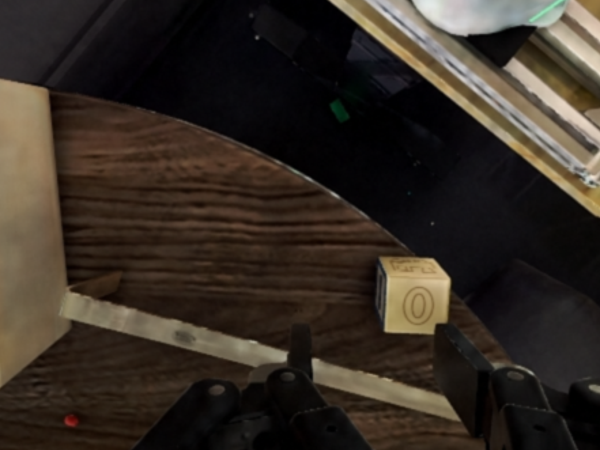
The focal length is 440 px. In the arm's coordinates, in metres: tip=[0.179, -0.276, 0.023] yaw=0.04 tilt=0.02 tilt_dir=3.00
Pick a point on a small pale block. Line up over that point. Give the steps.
Small pale block: at (418, 294)
Spot straight below the gripper: (348, 282)
Gap right in the image ≈ 0.029 m
Gap up in the image ≈ 0.004 m
Image right, in the arm's axes = (cos(yaw), sin(yaw)) = (cos(0.04), sin(0.04)) = (0.999, 0.040)
Image up, in the arm's axes = (-sin(yaw), cos(yaw)) = (-0.040, 0.999)
Move = gap right × image right + gap up × image up = 0.029 × (0.999, 0.040) + 0.004 × (-0.040, 0.999) = (0.029, 0.005) m
Goal = tip + move = (0.179, -0.276) + (0.029, 0.005) = (0.208, -0.271) m
Length of the move = √(0.029² + 0.005²) = 0.029 m
Lined up to begin with (within 0.02 m)? 0.029 ≥ 0.02, so no
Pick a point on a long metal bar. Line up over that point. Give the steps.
Long metal bar: at (78, 295)
Spot straight below the gripper: (348, 282)
Gap right in the image ≈ -0.127 m
Gap up in the image ≈ 0.007 m (measured in the arm's xy plane; from this camera angle, the point appears below the landing spot)
Image right, in the arm's axes = (cos(yaw), sin(yaw)) = (cos(0.04), sin(0.04)) = (0.999, 0.040)
Image up, in the arm's axes = (-sin(yaw), cos(yaw)) = (-0.040, 0.999)
Move = gap right × image right + gap up × image up = -0.127 × (0.999, 0.040) + 0.007 × (-0.040, 0.999) = (-0.127, 0.002) m
Goal = tip + move = (0.179, -0.276) + (-0.127, 0.002) = (0.052, -0.274) m
Length of the move = √((-0.127)² + 0.002²) = 0.127 m
Lined up to begin with (within 0.02 m)? 0.127 ≥ 0.02, so no
